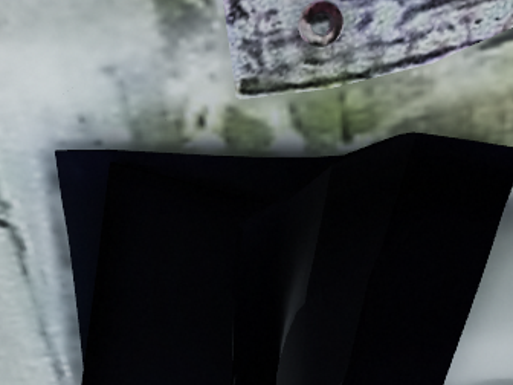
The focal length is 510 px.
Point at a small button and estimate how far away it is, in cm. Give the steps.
Location: (329, 19)
Edge pixels: (298, 22), (343, 22)
Span in pixels = 343 - 298 = 45 px
Physical span ~ 1.3 cm
Distance from the camera = focal length * physical span / span in pixels = 510 * 1.3 / 45 = 14.7 cm
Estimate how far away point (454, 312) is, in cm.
17.2
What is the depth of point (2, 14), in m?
0.154
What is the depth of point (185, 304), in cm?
17.3
